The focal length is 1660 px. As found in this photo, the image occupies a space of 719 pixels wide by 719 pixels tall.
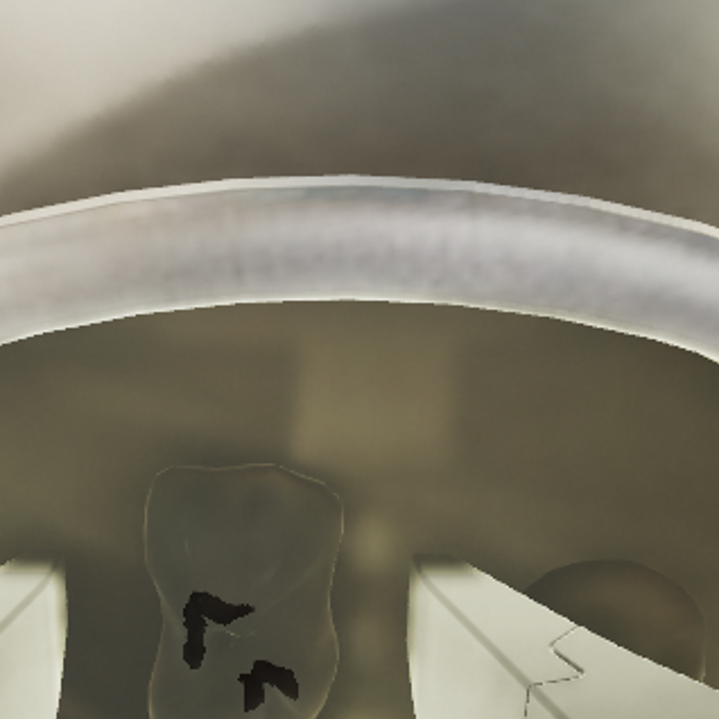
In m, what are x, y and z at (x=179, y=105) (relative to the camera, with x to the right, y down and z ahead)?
(-0.022, -0.031, 0.201)

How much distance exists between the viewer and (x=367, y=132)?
0.668 ft

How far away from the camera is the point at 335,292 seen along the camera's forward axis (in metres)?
0.144

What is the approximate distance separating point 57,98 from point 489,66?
52 mm

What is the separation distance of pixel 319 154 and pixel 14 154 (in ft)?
0.123

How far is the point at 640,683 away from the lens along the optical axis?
0.143m

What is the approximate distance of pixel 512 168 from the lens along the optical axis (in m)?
0.207

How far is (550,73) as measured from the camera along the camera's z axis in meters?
0.202

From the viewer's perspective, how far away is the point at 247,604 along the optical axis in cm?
18.3

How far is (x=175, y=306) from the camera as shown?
0.474 feet

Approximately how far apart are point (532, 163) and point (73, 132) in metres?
0.056

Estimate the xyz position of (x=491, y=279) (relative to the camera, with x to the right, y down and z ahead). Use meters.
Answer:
(0.011, -0.007, 0.143)

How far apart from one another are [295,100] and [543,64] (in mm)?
30

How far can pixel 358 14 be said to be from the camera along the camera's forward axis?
197mm

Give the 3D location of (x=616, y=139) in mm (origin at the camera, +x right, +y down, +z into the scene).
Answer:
(31, -27, 206)

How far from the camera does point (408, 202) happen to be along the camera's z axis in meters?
0.140
